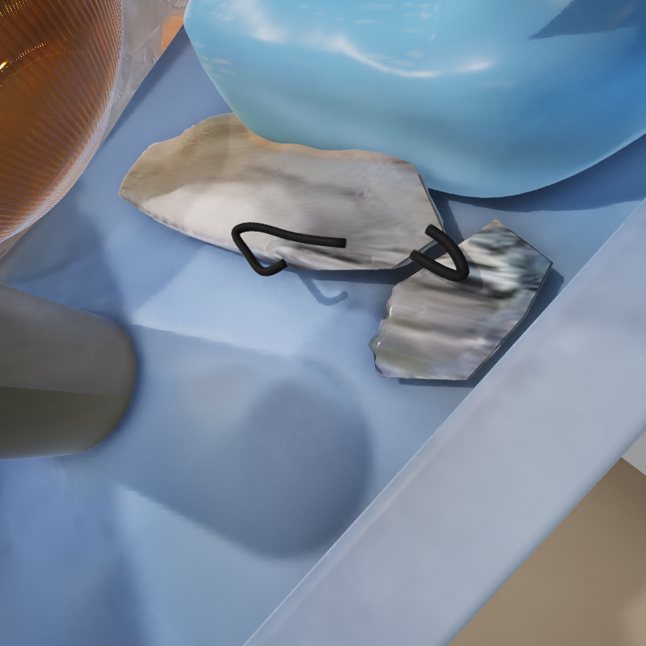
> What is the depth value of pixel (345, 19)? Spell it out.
eleven centimetres
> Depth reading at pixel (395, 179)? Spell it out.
thirteen centimetres
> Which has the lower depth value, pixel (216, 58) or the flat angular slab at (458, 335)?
the flat angular slab at (458, 335)
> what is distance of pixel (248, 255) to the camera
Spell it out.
thirteen centimetres
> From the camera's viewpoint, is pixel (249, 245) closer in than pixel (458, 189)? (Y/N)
N
